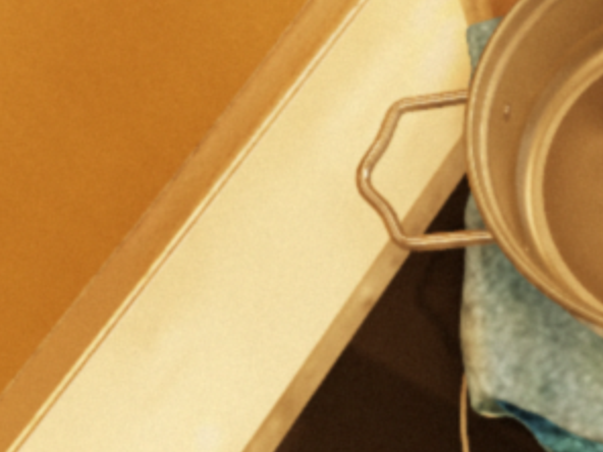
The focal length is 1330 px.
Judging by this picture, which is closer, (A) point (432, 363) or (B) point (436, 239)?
(B) point (436, 239)

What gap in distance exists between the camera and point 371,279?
0.995 feet

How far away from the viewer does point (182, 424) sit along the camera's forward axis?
0.305 meters

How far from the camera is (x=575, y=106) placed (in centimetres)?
29.8

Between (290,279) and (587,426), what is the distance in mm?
82

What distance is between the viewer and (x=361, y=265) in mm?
311

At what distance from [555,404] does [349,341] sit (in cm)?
5.2

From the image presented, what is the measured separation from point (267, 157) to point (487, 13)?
0.065 meters

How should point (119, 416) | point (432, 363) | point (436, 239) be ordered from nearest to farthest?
point (436, 239) < point (432, 363) < point (119, 416)

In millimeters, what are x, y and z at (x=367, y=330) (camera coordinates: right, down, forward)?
(15, 24, 298)

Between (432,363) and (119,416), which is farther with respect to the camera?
(119,416)

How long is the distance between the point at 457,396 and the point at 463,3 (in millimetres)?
99

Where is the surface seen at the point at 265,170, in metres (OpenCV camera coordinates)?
(-0.009, -0.014, 0.330)

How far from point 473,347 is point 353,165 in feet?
0.211

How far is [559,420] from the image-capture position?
0.267 meters

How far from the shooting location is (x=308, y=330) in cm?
30.7

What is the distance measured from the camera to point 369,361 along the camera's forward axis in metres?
0.295

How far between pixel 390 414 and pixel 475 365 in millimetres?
23

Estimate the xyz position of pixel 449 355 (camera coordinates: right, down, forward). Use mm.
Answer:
(32, 28, 290)

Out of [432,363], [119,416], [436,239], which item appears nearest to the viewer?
[436,239]

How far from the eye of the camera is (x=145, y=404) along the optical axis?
0.310 metres

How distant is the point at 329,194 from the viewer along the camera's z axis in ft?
1.055
